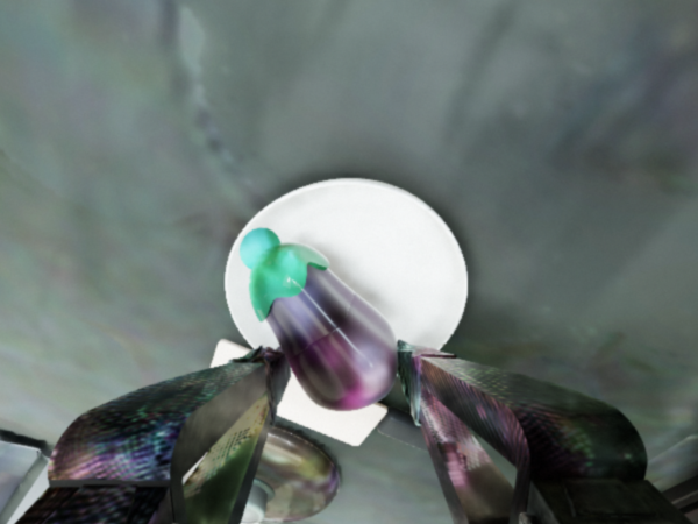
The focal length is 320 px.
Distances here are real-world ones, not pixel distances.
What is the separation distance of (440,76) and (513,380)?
0.305 feet

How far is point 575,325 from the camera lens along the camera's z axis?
150 mm

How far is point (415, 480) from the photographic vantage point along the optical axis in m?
0.223

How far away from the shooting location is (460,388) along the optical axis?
0.077m

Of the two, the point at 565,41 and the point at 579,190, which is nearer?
the point at 565,41

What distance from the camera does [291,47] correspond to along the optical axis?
0.341ft

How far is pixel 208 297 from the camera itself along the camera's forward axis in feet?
0.518

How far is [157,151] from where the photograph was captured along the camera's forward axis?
12.4 cm

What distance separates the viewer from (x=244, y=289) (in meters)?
0.144

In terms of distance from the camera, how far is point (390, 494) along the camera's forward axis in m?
0.235

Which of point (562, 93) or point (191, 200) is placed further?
point (191, 200)

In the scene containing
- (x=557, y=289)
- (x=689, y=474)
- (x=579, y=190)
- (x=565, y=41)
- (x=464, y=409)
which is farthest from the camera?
(x=689, y=474)

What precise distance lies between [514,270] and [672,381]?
4.16 inches

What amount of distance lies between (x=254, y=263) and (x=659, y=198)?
147 mm

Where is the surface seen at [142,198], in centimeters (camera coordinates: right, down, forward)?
(-8.8, -2.7, 13.4)

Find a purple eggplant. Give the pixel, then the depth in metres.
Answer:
[299, 313], 0.107 metres

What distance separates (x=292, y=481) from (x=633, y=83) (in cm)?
25.9

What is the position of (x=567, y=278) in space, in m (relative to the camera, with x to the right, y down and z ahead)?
(0.092, 0.007, 0.139)
